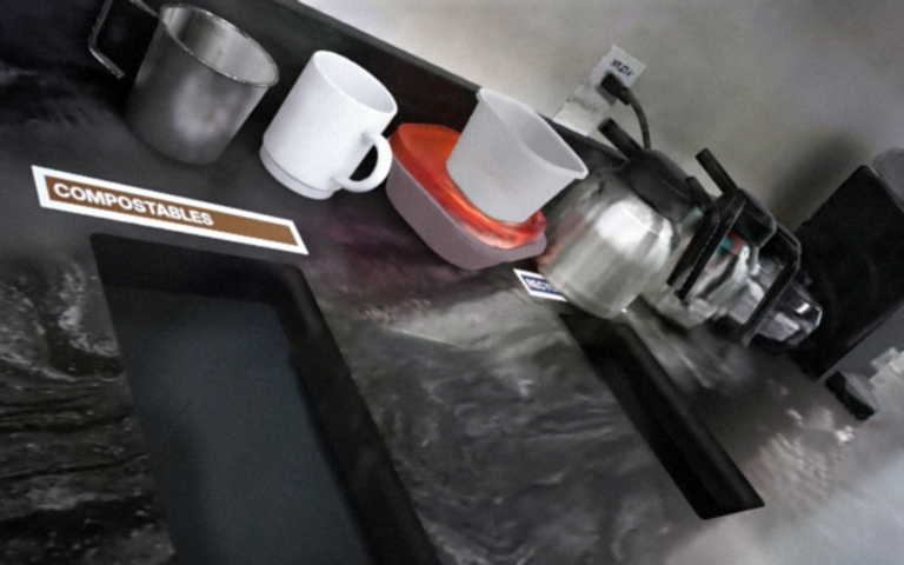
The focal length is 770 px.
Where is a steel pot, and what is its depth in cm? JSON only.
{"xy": [593, 227], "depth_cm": 75.8}
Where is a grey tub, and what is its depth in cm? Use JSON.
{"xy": [511, 151], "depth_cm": 64.4}
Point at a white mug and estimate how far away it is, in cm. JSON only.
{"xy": [318, 152], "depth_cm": 58.5}
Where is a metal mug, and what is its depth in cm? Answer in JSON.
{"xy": [200, 70], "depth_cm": 49.3}
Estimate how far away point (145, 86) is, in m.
0.512
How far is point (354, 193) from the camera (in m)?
0.671
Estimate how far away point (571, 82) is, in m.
0.835
